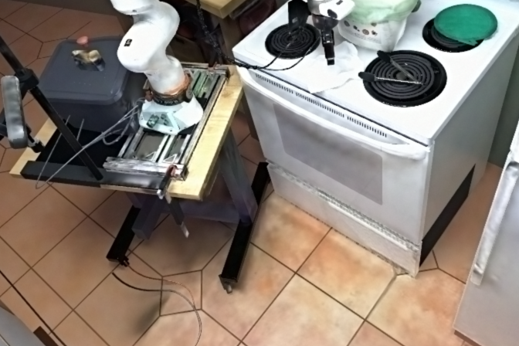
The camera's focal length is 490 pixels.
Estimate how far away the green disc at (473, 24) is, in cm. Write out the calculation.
Real size ≈ 19.2 cm
Endpoints: (437, 13), (495, 31)
Apparent size = √((495 - 437)² + (31 - 13)²) = 61 px
Depth = focal length · real size / apparent size = 490 · 19.2 / 61 = 154.2 cm
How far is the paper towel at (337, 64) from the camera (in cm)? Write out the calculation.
Real size ≈ 16.9 cm
Endpoints: (306, 75), (358, 57)
Apparent size = √((358 - 306)² + (75 - 57)²) = 55 px
Depth = focal length · real size / apparent size = 490 · 16.9 / 55 = 150.6 cm
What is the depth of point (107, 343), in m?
2.036
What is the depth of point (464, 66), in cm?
146.3
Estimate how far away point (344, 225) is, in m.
2.081
